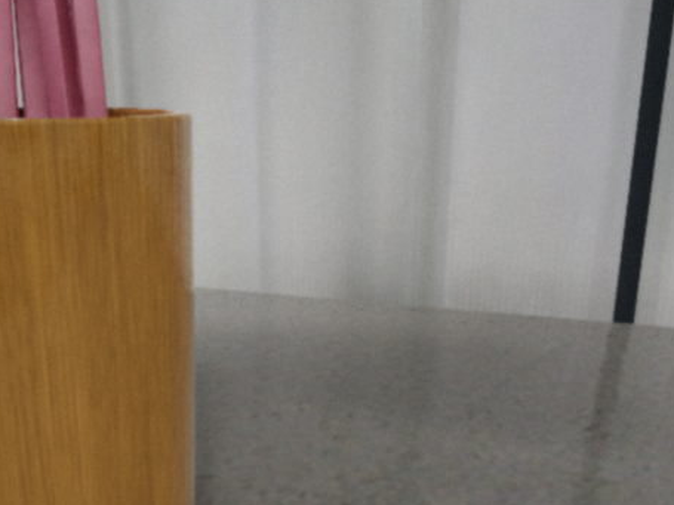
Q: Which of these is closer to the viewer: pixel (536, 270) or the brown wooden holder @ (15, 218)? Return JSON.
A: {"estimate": "brown wooden holder @ (15, 218)"}
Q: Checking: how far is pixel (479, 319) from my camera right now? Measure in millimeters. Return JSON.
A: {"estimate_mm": 427}
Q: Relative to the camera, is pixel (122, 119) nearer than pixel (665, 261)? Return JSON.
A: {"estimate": true}
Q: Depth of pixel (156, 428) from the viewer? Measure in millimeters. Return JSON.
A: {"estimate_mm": 174}
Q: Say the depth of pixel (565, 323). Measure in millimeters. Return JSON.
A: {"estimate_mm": 426}
